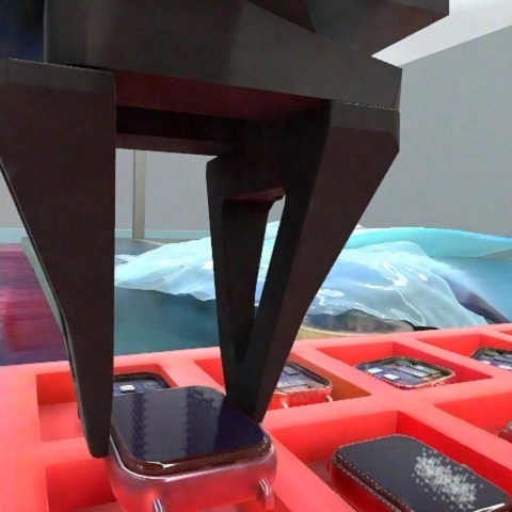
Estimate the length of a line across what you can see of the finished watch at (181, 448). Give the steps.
True span ≈ 3.6 cm
Edge pixels: (108, 448), (276, 448)
Span in the image = 276 - 108 = 168 px
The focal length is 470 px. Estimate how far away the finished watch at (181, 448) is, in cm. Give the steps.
Depth = focal length · true span / span in the image = 470 · 3.6 / 168 = 10.1 cm
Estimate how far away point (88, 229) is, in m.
0.080
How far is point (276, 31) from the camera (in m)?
0.091
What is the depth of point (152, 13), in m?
0.079
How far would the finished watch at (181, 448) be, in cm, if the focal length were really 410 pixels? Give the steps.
Depth = focal length · true span / span in the image = 410 · 3.6 / 168 = 8.8 cm
